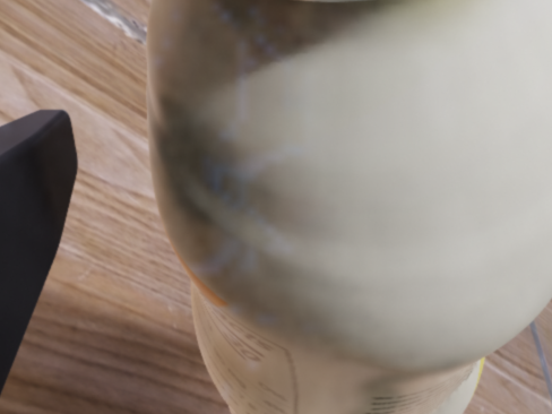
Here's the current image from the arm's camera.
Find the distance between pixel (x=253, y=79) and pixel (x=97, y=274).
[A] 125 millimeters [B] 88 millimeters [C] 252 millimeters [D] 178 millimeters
[C]
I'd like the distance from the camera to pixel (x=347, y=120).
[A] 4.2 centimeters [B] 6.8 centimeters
[B]
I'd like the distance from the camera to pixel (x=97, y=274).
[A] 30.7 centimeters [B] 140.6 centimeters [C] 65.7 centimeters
[A]
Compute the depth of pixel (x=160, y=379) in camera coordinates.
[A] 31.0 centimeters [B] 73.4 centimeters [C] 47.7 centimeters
[A]
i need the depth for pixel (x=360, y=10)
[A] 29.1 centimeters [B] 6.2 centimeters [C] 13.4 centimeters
[B]
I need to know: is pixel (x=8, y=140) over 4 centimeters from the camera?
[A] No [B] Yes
[B]
